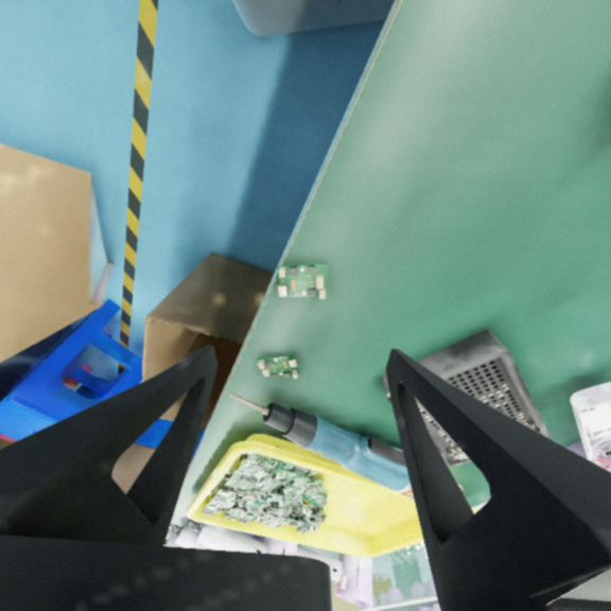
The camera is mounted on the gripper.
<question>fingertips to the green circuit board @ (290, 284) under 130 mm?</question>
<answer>Yes</answer>
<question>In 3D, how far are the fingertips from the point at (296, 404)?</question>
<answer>140 mm</answer>
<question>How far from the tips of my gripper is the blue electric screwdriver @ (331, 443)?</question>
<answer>151 mm</answer>
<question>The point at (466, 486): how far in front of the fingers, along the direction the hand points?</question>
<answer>67 mm</answer>
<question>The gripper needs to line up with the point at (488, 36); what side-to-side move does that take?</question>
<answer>73 mm to the right</answer>
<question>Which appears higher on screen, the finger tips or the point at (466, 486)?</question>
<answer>The finger tips</answer>
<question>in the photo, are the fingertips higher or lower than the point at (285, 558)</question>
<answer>Higher</answer>
